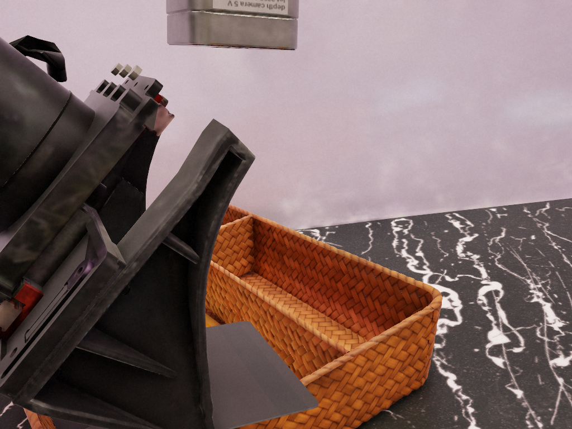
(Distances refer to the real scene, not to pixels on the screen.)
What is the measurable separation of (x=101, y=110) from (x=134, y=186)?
0.075 m

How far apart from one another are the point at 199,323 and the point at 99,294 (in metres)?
0.040

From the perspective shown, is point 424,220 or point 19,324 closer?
point 19,324

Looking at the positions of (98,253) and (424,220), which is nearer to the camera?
(98,253)

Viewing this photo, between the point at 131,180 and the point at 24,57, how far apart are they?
8.8 cm

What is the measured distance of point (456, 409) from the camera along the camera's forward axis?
37.0cm

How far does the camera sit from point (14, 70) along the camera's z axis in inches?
7.33

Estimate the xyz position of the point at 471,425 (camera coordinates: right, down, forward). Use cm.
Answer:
(11.5, 13.1, 35.6)

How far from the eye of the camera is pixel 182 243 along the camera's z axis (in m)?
0.184

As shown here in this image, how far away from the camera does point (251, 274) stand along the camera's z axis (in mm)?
584

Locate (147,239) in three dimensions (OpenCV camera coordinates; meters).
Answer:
(-0.040, 0.007, 0.167)

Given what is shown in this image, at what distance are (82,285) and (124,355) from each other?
3.3cm

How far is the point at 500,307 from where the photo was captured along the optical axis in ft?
1.542

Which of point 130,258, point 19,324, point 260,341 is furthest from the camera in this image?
point 260,341

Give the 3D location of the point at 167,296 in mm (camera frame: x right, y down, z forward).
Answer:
(-40, 28, 194)

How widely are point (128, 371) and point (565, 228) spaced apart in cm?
51.5

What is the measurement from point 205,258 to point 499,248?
0.450 meters

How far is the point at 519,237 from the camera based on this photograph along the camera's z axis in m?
0.580

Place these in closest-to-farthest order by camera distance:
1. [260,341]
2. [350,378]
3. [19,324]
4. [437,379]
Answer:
[19,324], [260,341], [350,378], [437,379]

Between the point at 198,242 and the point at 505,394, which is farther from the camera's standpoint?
the point at 505,394

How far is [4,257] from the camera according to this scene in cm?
18.1

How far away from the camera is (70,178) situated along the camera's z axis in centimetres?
18.3

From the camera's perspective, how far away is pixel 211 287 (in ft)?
1.633
